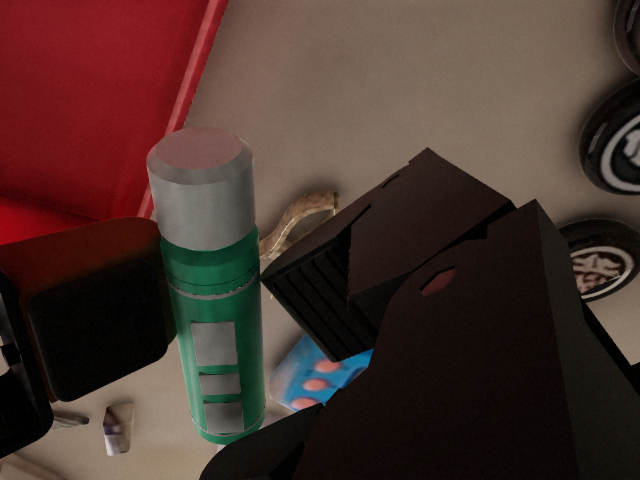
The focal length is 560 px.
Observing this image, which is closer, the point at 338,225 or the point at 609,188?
the point at 338,225

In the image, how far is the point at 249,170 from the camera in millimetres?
95

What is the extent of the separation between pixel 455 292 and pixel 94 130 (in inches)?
6.04

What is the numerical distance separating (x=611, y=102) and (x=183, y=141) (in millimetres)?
131

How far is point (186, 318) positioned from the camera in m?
0.11

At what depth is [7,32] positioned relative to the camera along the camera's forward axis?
5.78 inches

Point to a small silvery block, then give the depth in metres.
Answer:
(123, 416), 0.298 metres

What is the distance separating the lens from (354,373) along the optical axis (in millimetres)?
256

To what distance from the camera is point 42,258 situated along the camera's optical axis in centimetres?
9.6

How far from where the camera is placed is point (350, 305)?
0.218ft

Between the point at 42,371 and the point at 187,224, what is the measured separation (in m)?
0.04

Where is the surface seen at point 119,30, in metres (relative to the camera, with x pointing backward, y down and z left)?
(-0.147, -0.055, 0.053)

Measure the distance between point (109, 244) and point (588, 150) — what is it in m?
0.14

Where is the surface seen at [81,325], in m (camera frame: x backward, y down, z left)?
(-0.094, 0.014, 0.040)

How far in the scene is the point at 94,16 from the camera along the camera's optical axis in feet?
0.47

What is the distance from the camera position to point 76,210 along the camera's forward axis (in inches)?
7.67

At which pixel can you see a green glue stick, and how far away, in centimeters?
(213,342), 11.2 centimeters

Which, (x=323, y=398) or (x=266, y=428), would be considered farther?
(x=323, y=398)

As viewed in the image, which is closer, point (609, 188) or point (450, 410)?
point (450, 410)
